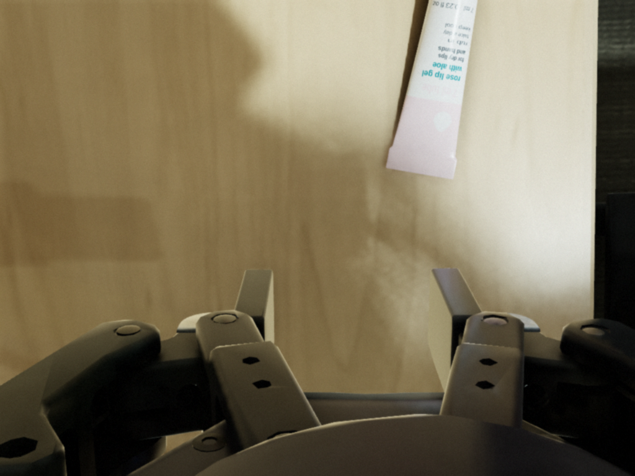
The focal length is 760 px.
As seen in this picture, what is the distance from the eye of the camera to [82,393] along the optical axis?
0.428ft

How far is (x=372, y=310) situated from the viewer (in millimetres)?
274

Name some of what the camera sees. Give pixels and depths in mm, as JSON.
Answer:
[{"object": "small white tube", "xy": [428, 116], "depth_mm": 257}]

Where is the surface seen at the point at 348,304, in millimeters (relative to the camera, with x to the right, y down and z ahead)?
(11, 24, 274)

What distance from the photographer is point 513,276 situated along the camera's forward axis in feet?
0.895

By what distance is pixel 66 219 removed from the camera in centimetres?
26.8

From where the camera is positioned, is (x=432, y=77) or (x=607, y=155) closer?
(x=432, y=77)

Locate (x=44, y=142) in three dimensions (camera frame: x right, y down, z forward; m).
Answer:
(-0.094, -0.033, 0.265)

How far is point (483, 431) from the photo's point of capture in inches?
2.62

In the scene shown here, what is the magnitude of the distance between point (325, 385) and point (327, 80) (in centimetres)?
10.9

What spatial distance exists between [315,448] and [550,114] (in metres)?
0.224

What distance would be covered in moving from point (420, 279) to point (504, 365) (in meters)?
0.148

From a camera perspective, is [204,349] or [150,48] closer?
[204,349]

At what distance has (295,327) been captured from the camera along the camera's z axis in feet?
0.901

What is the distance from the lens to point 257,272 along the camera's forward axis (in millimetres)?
195

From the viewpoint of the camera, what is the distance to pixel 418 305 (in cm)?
27.4

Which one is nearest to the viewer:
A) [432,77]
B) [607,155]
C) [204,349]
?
[204,349]
